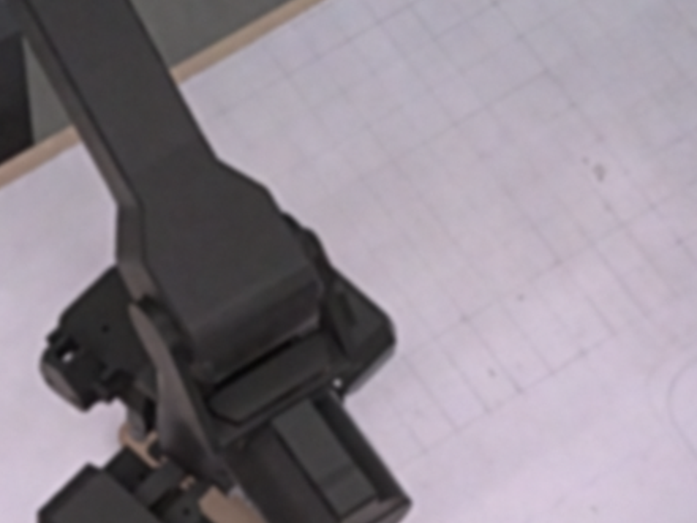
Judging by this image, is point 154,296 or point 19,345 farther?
point 19,345

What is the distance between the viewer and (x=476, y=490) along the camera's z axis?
1.598 metres

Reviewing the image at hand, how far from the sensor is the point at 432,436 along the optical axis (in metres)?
1.609

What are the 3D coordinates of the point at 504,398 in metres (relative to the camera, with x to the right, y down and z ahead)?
(0.079, 0.069, 1.619)

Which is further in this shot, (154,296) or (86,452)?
(86,452)

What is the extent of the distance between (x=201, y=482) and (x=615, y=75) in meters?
0.373

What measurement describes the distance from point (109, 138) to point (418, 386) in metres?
0.376

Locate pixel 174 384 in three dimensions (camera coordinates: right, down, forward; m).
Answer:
(-0.072, 0.051, 1.320)

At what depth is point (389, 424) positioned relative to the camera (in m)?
1.611

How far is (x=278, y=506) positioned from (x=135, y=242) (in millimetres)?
132

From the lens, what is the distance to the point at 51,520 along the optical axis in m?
1.439

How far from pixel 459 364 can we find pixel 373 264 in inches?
2.74

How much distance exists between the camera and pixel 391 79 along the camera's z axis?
169.3 centimetres

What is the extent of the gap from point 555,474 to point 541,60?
9.22 inches

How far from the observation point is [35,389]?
63.48 inches

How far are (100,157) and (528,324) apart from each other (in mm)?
393

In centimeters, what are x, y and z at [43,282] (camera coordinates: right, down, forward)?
(-15.6, 1.0, 163.7)

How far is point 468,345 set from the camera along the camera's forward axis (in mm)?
1631

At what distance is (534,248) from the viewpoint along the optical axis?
5.430 feet

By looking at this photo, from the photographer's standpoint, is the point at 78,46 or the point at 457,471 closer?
the point at 78,46

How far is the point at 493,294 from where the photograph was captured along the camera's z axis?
1643mm
